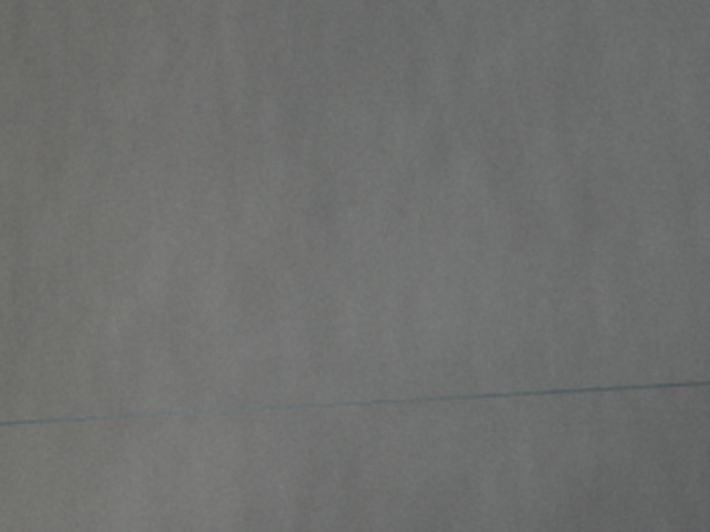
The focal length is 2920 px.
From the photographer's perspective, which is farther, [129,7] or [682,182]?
[129,7]

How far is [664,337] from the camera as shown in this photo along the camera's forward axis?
8.633ft

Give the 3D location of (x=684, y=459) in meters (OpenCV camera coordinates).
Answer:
(0.293, 0.172, 2.582)

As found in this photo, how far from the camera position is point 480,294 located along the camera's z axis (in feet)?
8.804

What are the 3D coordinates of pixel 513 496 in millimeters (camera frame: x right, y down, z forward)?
(141, 206, 2601)

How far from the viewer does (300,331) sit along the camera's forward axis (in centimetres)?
270.4

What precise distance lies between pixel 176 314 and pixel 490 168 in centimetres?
32.5

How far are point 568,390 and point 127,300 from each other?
43.2cm

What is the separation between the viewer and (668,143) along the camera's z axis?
270.6 centimetres

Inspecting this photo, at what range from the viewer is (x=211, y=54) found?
2.838 m

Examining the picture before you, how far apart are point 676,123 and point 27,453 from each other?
676 mm

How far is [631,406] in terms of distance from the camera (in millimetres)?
2612

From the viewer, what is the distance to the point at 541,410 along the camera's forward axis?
103.43 inches

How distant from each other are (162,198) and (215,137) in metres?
0.079

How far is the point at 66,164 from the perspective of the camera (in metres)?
2.822

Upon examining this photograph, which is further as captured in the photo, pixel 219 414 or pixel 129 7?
pixel 129 7

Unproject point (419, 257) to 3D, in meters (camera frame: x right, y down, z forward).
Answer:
(0.060, -0.008, 2.710)

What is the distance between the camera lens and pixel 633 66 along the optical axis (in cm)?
274.4

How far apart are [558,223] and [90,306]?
0.448 meters

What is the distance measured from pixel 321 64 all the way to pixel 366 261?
215 mm
